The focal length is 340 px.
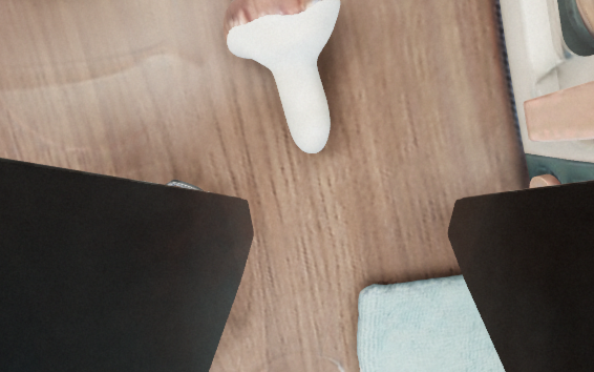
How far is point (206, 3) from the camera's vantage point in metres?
0.176

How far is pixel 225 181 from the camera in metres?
0.189

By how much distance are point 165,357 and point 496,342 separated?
0.055 meters

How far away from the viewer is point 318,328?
0.199 m

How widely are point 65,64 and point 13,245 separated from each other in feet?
0.650

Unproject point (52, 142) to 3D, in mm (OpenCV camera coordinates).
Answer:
(-126, -24, 192)

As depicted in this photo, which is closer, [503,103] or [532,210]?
[532,210]

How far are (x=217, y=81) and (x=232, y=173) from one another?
0.163 feet

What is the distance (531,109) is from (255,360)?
19.7 centimetres

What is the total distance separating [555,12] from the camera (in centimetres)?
13.6

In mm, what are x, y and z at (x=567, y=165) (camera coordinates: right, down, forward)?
(125, -9, 141)

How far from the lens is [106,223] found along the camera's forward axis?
3.6cm

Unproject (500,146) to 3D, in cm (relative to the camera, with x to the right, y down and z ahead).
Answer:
(11.4, -2.2, 17.6)

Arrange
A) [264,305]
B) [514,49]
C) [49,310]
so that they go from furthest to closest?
[264,305] > [514,49] > [49,310]

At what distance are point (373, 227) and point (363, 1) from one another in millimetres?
122

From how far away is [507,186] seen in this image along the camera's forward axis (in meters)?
0.179

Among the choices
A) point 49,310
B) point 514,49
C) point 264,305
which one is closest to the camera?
point 49,310

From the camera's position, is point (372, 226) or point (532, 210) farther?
point (372, 226)

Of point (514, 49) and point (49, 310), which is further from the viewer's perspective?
point (514, 49)

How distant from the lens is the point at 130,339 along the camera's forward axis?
4.1 centimetres

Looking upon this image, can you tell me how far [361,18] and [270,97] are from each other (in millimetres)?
64

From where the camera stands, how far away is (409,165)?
0.593ft

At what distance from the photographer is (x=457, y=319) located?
7.22 inches
